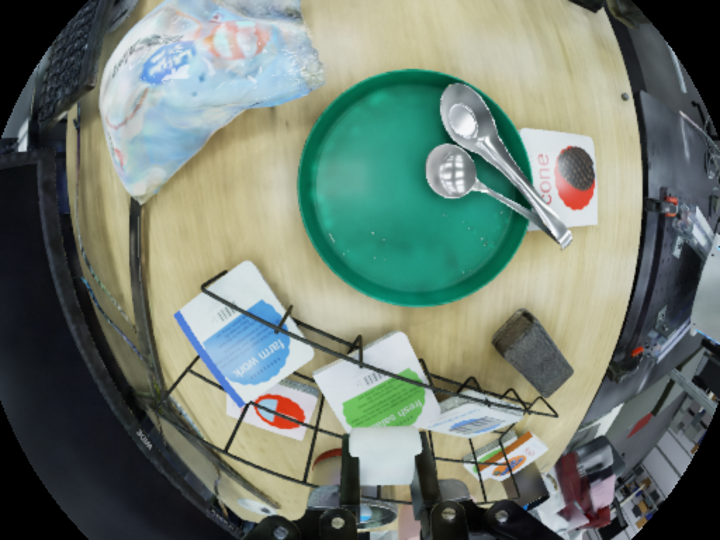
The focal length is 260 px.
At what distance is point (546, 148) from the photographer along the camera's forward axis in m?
0.171

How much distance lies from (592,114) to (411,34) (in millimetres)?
207

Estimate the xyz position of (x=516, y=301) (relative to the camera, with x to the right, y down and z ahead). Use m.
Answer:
(0.155, 0.031, 0.227)

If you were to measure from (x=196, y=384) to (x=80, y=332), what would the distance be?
0.521 ft

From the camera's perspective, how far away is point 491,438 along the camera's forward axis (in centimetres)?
29.2

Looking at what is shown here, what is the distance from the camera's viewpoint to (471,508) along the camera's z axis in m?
0.060

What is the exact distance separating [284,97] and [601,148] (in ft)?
1.012

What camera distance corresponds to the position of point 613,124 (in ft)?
0.542

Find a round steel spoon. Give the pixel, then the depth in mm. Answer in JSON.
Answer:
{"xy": [456, 177], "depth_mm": 189}

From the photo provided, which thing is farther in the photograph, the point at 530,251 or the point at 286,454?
the point at 286,454

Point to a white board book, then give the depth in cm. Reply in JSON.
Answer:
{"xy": [454, 422], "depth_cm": 23.4}

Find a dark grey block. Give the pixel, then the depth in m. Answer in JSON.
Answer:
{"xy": [537, 356], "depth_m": 0.213}

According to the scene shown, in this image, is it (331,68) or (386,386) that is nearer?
(331,68)

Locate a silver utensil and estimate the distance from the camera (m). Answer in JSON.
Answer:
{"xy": [481, 128], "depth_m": 0.174}

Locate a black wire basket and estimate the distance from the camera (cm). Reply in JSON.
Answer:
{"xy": [360, 353], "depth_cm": 20.1}

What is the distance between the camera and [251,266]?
0.205 meters

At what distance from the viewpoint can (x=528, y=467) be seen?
31.0 cm

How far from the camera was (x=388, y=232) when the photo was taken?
20.5 centimetres

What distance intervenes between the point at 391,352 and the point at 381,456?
0.440 ft

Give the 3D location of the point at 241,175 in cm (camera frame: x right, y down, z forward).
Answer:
(-9.9, -7.9, 19.5)

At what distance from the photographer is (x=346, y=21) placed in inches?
6.06

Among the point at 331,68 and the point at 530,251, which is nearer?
the point at 331,68
